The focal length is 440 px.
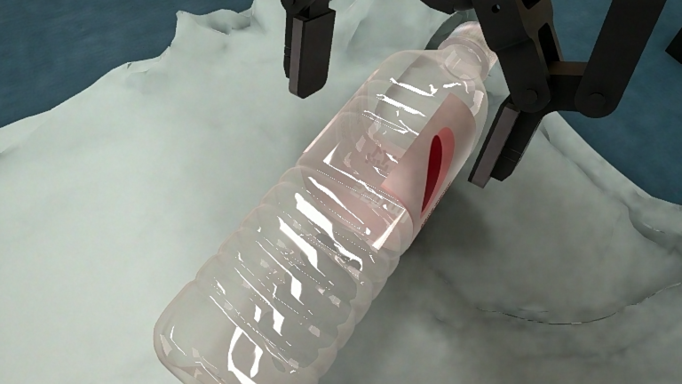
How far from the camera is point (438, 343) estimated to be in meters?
0.198

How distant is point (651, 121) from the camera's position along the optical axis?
26.7 centimetres

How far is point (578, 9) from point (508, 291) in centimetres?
23.2

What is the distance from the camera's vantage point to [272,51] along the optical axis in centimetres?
30.7

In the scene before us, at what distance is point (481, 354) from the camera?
19.8 cm

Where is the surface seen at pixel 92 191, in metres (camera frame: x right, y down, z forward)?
(-0.147, 0.000, 0.260)

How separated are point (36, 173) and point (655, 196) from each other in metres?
0.361

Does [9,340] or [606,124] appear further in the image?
[606,124]

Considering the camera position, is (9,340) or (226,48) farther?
(226,48)

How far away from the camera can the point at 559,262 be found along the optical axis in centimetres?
21.8

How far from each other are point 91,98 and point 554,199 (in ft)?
0.972

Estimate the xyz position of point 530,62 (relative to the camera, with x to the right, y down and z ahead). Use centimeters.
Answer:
(6.0, -4.1, 13.9)

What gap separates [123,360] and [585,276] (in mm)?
225

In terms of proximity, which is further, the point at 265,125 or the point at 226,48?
the point at 226,48

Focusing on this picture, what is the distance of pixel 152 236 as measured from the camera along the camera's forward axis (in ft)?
0.806

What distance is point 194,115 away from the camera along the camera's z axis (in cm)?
28.8

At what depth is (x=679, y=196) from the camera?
0.790 ft
